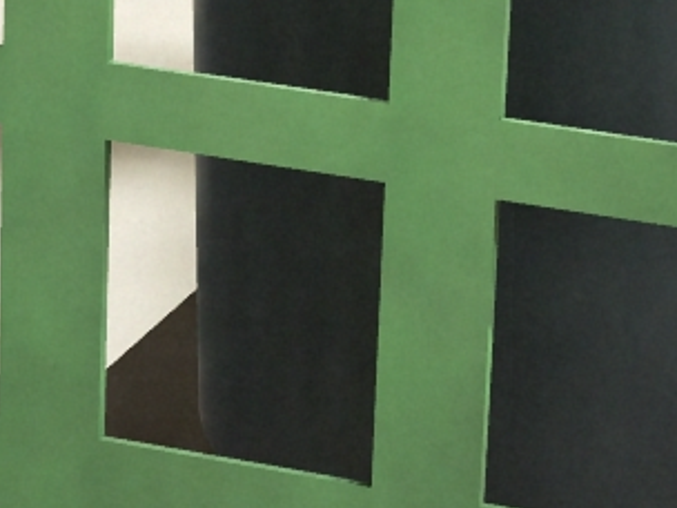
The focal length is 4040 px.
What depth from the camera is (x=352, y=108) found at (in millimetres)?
280

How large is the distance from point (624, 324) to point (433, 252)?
0.078m

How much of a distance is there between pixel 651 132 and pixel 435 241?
0.072 metres

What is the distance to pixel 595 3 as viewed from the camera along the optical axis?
0.344 metres

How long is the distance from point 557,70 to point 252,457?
0.056 meters

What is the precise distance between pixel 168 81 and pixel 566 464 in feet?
0.293

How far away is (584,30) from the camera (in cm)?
34.5

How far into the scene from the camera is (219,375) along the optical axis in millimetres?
385

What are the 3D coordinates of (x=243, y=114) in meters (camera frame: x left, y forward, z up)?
(0.007, 0.283, 0.010)

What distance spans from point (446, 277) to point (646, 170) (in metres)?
0.017

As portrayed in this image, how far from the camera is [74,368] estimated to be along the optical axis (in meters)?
0.294

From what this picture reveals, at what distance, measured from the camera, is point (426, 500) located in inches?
11.30

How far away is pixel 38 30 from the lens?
287 millimetres

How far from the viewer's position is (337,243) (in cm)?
36.2

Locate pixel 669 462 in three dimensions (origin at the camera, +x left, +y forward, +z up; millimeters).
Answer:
(-30, 362, -19)

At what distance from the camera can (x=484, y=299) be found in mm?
281

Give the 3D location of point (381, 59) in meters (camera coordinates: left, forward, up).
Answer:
(-0.004, 0.352, 0.017)
